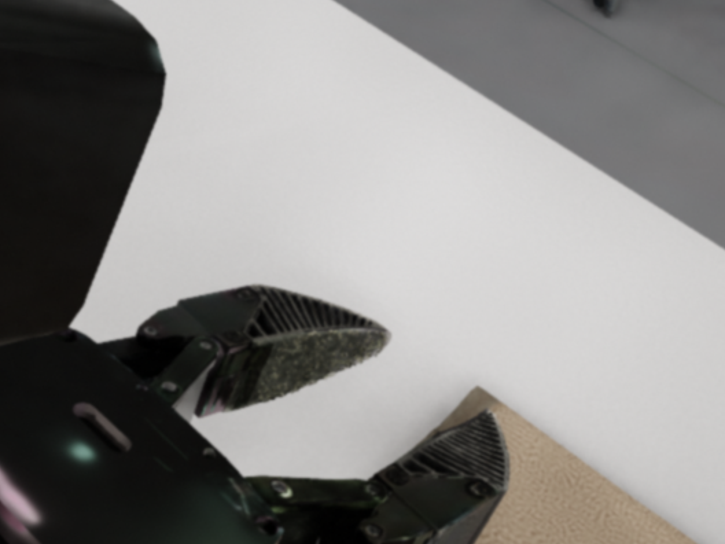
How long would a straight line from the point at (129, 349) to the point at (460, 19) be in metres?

1.63 m

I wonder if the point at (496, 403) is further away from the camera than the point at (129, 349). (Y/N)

Y

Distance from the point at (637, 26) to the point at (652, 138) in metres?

0.30 m

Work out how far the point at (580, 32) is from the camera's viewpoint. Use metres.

1.77 m

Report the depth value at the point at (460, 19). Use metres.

1.80 m

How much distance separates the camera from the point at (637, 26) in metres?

1.78 m

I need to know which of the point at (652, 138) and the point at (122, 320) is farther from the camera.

The point at (652, 138)

